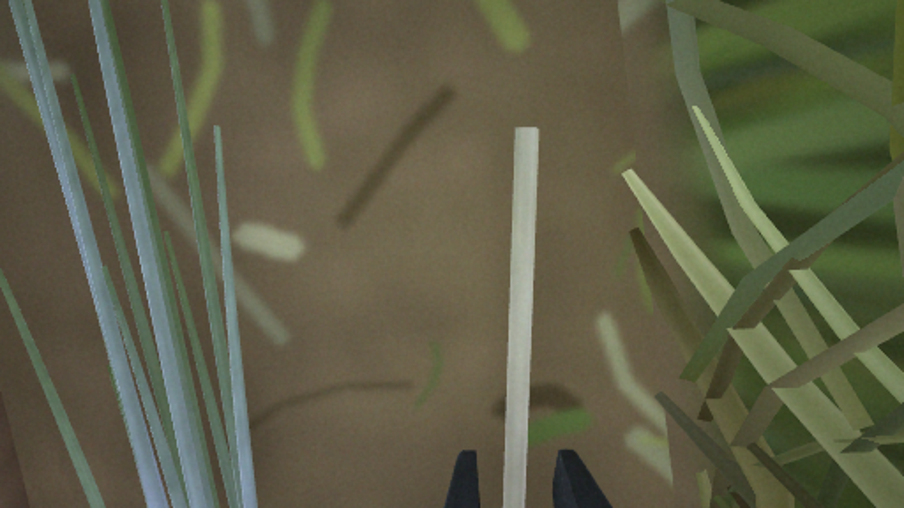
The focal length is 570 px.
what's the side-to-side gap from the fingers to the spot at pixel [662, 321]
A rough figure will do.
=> Right 3 cm
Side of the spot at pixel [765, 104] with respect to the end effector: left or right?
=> Right
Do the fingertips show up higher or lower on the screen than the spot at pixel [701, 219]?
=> Lower
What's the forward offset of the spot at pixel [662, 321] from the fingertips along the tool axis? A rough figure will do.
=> About 2 cm
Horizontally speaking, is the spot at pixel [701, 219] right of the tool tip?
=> Yes
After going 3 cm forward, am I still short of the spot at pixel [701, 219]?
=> No
